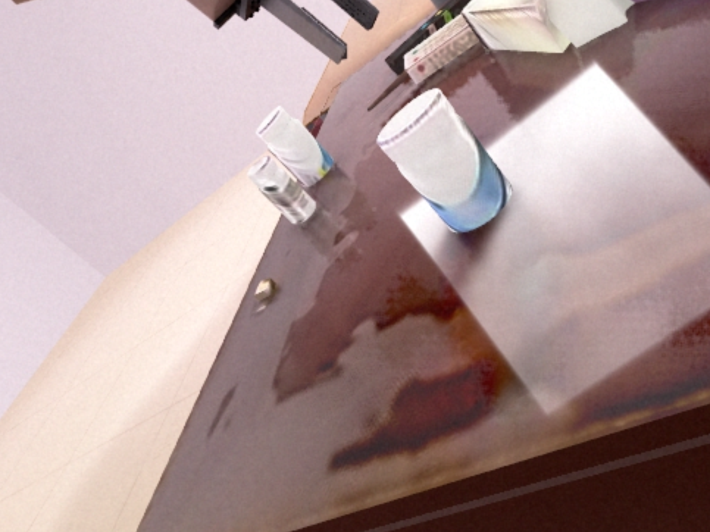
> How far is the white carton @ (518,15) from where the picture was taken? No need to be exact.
The depth is 45cm.
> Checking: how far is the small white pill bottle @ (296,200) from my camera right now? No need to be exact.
The depth is 56cm.
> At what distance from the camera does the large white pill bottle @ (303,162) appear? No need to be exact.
Approximately 62cm.
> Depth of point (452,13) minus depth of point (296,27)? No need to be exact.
Around 19cm, I think.
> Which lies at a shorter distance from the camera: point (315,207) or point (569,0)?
Point (569,0) is the nearer one.
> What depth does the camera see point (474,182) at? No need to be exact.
Maybe 33cm.
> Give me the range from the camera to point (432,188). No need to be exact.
Maybe 33cm.
